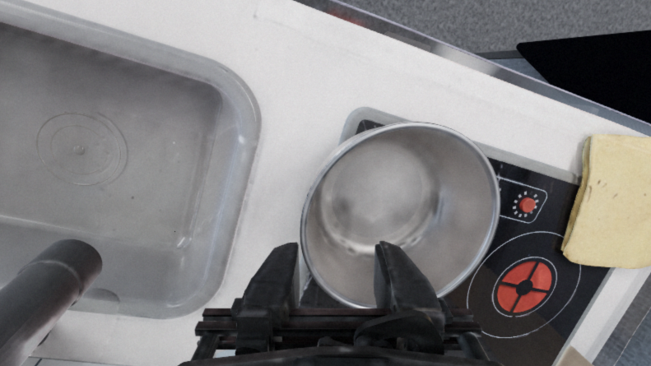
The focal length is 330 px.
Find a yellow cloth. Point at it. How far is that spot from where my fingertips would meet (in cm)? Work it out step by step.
Where the fingertips would meet: at (335, 262), depth ≈ 15.9 cm
Yellow cloth: at (635, 212), depth ≈ 26.4 cm
Forward = object depth - fingertip depth = 26.4 - 15.9 = 10.5 cm
Right of the fingertips ≈ 24.5 cm
Down from the fingertips ≈ -1.1 cm
Distance = √(forward² + right² + down²) = √(10.5² + 24.5² + (-1.1)²) = 26.7 cm
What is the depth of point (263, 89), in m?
0.20
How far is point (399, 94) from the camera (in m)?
0.22
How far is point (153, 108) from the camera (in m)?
0.25
